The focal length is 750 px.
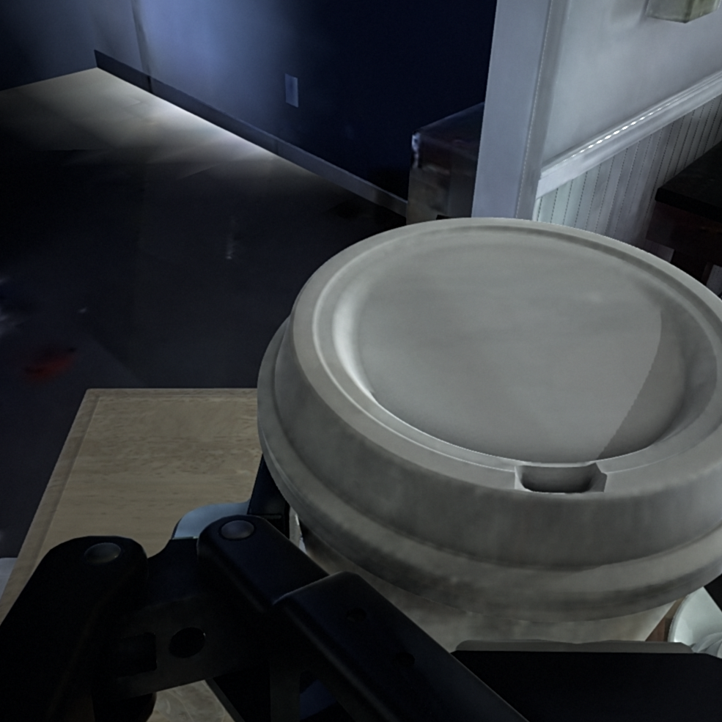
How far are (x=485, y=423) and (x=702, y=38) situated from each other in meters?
1.305

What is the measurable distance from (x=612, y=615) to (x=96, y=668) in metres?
0.073

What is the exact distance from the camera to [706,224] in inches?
50.60

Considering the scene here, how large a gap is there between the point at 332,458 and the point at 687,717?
0.055m

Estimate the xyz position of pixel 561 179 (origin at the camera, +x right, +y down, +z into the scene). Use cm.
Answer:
(27.9, -25.4, 103.8)

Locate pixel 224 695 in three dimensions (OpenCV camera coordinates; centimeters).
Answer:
(-2.0, 5.0, 11.1)

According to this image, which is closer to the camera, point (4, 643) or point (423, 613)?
point (4, 643)

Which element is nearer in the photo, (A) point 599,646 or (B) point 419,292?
(A) point 599,646

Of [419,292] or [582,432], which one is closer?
[582,432]

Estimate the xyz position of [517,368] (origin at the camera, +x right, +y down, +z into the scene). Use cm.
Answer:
(2.6, 0.1, 12.4)

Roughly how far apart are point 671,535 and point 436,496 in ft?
0.108

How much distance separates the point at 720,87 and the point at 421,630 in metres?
1.493

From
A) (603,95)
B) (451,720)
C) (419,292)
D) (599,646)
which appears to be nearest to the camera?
(451,720)

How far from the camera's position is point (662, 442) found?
10.6 cm

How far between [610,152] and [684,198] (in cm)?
23.9

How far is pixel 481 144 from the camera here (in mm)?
957

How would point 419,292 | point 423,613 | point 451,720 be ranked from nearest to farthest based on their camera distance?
point 451,720, point 423,613, point 419,292

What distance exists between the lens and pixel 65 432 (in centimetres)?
189.1

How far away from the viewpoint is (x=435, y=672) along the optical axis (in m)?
0.079

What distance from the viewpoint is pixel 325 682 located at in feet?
0.275

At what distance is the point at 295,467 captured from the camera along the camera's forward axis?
0.115 metres

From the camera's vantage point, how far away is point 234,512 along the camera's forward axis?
0.127 metres

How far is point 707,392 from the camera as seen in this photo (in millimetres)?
115
